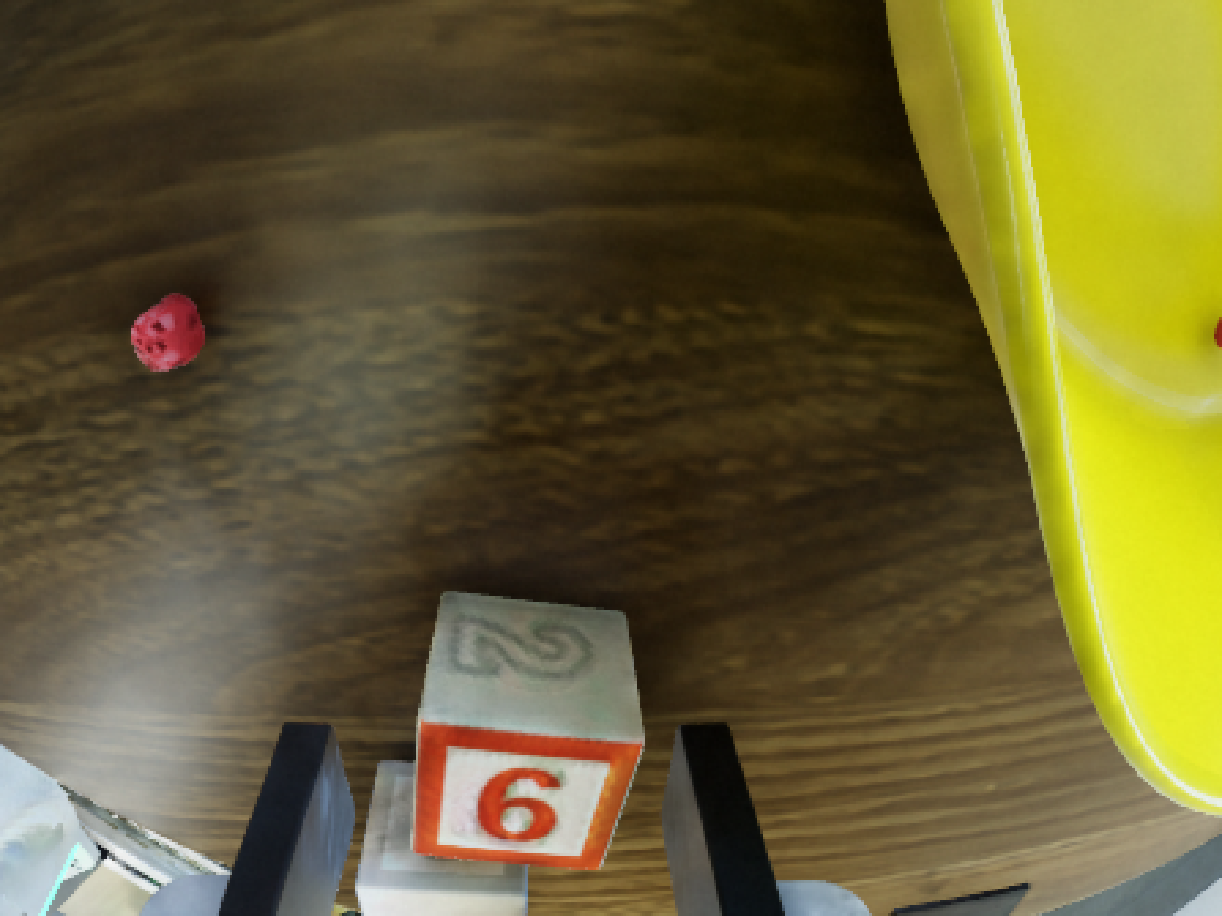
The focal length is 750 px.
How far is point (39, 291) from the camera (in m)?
0.090
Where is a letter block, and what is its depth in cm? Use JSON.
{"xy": [537, 671], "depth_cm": 10.3}
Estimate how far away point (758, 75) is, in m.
0.077
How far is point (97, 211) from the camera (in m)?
0.085
